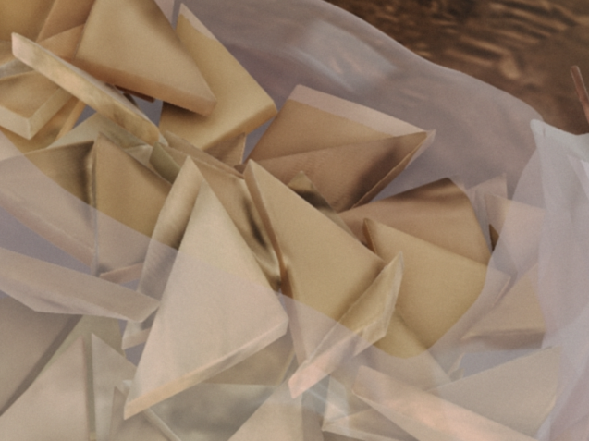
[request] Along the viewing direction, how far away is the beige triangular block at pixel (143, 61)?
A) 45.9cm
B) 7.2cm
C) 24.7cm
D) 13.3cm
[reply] A) 45.9cm
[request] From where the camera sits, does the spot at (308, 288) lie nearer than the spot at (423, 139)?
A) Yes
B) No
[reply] A) Yes
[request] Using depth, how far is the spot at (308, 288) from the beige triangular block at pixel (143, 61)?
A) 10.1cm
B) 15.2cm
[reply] A) 10.1cm
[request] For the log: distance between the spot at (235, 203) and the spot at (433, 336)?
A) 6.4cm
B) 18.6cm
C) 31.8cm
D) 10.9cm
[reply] A) 6.4cm
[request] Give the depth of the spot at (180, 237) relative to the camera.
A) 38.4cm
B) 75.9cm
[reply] A) 38.4cm
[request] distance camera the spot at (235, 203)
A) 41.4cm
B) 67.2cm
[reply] A) 41.4cm
